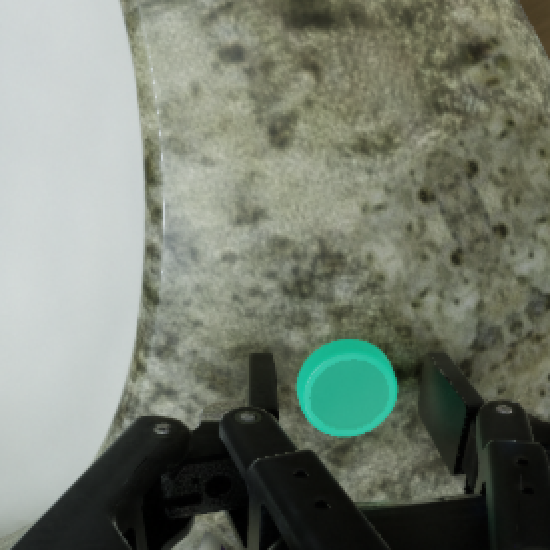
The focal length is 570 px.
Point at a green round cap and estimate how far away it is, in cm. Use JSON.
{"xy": [341, 377], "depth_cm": 16.5}
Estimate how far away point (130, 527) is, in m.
0.10
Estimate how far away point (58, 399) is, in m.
0.26
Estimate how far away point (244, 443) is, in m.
0.11
